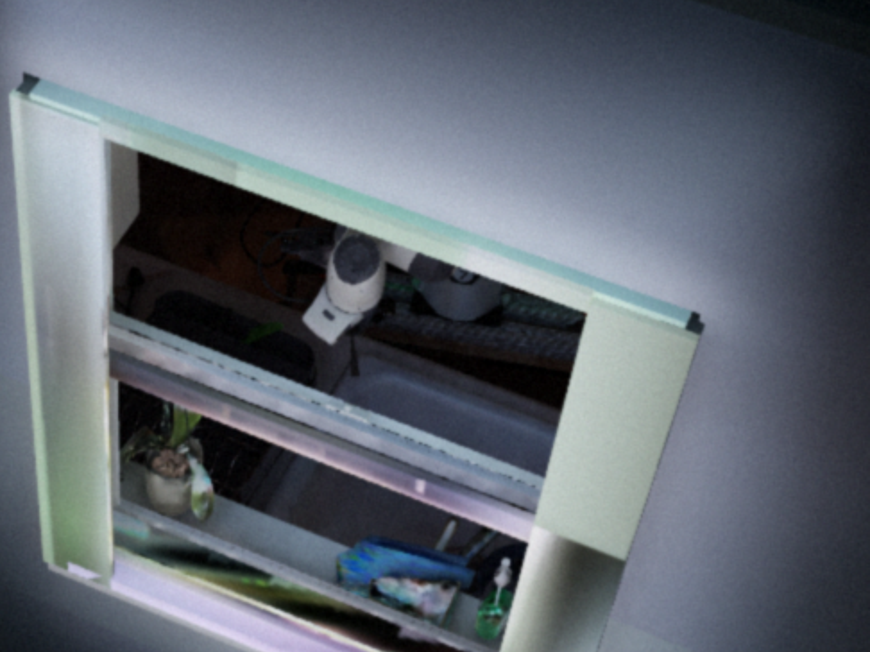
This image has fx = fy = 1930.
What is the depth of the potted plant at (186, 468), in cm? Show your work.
Physical span ≈ 14.7 cm
Edge pixels: (139, 428), (212, 491)
Apparent span = √((212 − 139)² + (491 − 428)²) = 96 px
Depth = focal length × physical span / apparent span = 1930 × 14.7 / 96 = 295.5 cm
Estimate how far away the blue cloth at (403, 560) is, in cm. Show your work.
Physical span ≈ 19.4 cm
Edge pixels: (336, 558), (467, 563)
Apparent span = √((467 − 336)² + (563 − 558)²) = 131 px
Depth = focal length × physical span / apparent span = 1930 × 19.4 / 131 = 285.8 cm
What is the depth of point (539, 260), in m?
2.008
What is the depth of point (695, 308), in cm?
196.6
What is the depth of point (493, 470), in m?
2.389
